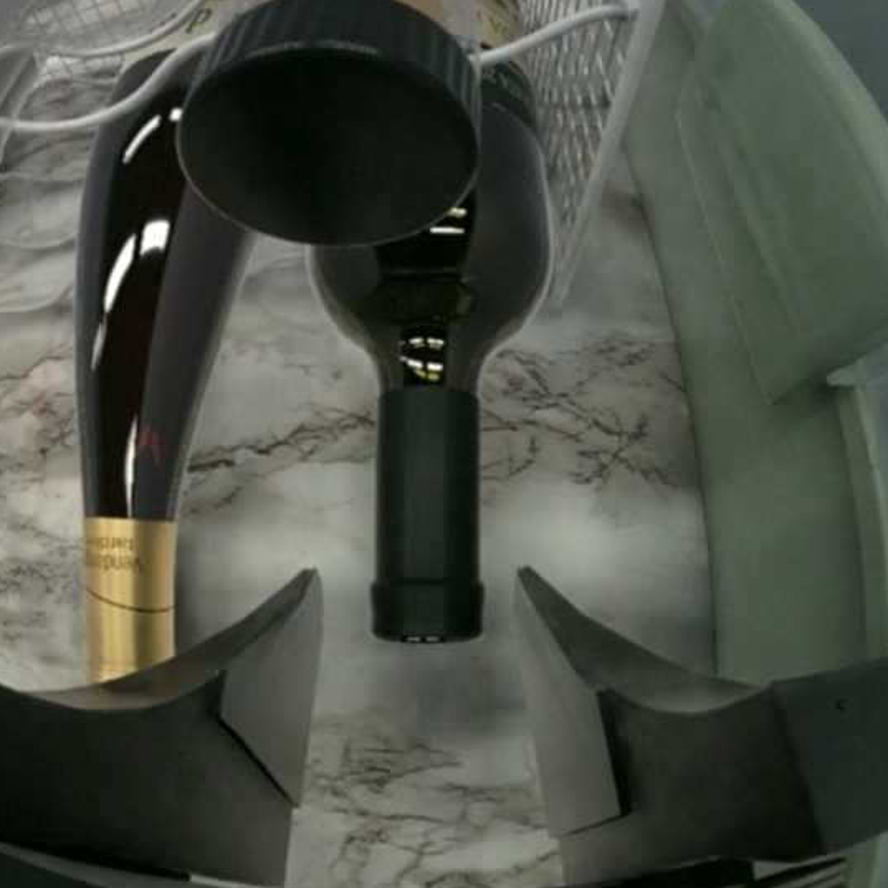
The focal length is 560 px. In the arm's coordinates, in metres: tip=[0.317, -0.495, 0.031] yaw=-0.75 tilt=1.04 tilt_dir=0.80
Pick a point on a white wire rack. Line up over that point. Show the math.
White wire rack: at (632, 65)
Spot straight below the gripper: (416, 561)
Error right in the image ≈ 0.049 m
Error up in the image ≈ 0.094 m
Image right, in the arm's axes = (cos(yaw), sin(yaw)) = (cos(-0.75), sin(-0.75)) = (0.732, -0.682)
Image up, in the arm's axes = (-sin(yaw), cos(yaw)) = (0.682, 0.732)
Move = error right × image right + error up × image up = 0.049 × (0.732, -0.682) + 0.094 × (0.682, 0.732) = (0.100, 0.035) m
Goal = tip + move = (0.317, -0.495) + (0.100, 0.035) = (0.417, -0.460) m
Length of the move = √(0.100² + 0.035²) = 0.106 m
Lined up already (within 0.02 m)? 0.106 ≥ 0.02, so no
